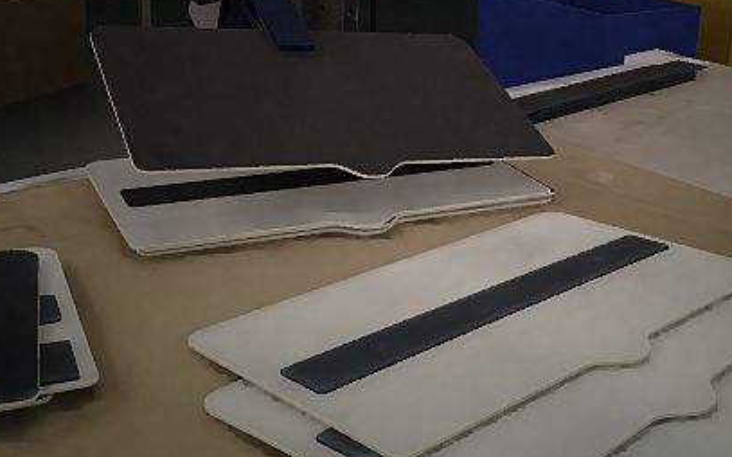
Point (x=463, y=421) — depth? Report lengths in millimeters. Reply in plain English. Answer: The picture puts point (x=463, y=421) at a depth of 429 millimeters.
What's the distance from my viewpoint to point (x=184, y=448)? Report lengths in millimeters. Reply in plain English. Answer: Point (x=184, y=448) has a depth from the camera of 436 millimeters.
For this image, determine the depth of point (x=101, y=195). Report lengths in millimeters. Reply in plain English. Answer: Looking through the camera, point (x=101, y=195) is about 679 millimeters away.
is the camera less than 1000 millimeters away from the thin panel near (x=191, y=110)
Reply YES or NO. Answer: YES.
